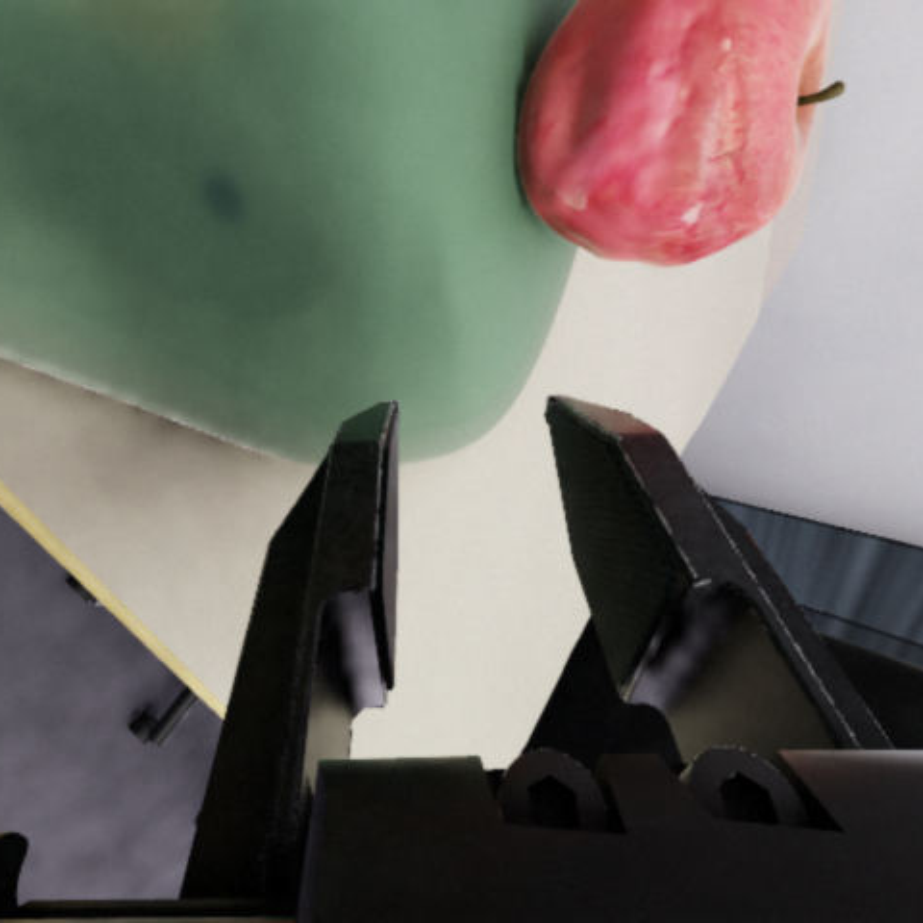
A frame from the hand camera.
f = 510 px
Prompt: How far away along the pointing direction is the surface at [204, 52] from the gripper fingertips in inches?
Response: 0.7 inches

Prompt: Tell me whether the pink apple at [600, 145] sits left of the fingers.
A) Yes B) No
Response: B

Prompt: In which direction and by how much should the end effector translate sideways to align with the surface at [135, 81]?
A) right 2.1 inches B) left 2.1 inches
Response: B

